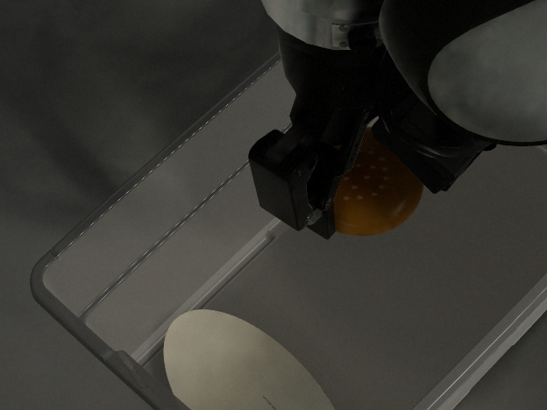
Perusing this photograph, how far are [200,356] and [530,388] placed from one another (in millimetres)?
183

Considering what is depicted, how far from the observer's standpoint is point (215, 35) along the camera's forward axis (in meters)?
0.936

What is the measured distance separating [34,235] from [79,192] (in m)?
0.039

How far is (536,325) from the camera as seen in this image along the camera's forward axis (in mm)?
804

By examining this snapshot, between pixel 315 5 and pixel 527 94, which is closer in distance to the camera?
pixel 527 94

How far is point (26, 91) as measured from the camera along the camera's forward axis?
0.923 m

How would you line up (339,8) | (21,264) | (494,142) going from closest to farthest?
(494,142), (339,8), (21,264)

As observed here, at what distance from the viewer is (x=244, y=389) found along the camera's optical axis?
0.789 m

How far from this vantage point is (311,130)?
71.1 centimetres

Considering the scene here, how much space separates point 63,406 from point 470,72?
0.389m

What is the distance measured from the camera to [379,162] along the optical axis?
0.801 metres

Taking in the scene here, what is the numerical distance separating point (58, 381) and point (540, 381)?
0.269 meters

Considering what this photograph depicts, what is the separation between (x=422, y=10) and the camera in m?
0.495

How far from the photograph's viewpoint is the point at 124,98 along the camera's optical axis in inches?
35.98

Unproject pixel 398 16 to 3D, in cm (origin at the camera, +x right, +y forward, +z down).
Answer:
(4.4, 50.8, -6.7)

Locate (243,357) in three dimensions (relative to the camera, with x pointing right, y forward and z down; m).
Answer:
(-0.017, 0.799, 0.085)

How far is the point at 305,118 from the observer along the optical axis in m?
0.713

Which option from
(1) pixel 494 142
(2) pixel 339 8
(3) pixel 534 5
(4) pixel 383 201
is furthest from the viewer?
(4) pixel 383 201

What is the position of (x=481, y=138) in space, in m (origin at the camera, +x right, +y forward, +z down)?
(0.077, 0.531, -0.025)

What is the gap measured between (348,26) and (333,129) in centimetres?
9.7

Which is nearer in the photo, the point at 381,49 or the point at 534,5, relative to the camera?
the point at 534,5

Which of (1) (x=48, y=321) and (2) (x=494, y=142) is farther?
(1) (x=48, y=321)

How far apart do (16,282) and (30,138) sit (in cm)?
10.4
